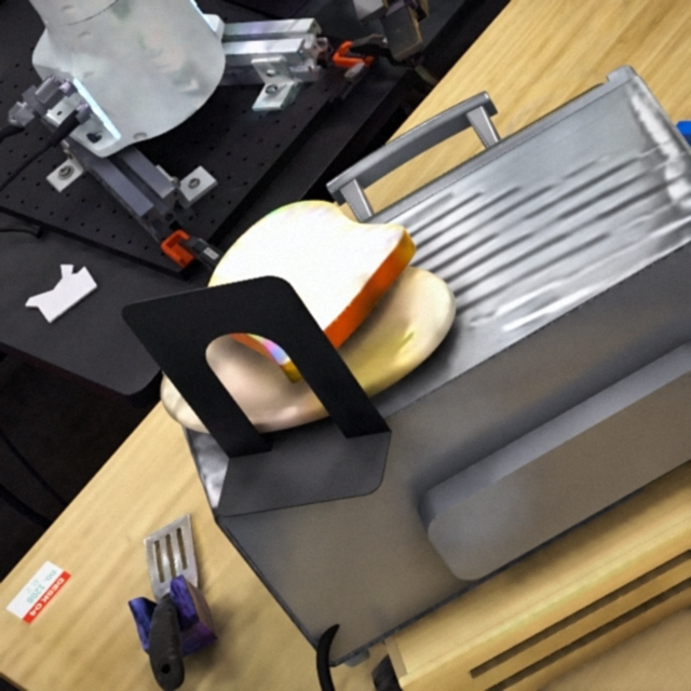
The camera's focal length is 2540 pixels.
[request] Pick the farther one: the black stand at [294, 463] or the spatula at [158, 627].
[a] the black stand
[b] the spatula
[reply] b
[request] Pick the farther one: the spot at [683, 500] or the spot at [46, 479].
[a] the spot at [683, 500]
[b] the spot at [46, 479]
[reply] b
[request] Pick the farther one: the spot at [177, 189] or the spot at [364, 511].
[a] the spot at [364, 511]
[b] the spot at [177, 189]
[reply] b
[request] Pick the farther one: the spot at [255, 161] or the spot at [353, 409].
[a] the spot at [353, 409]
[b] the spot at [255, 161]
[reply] b
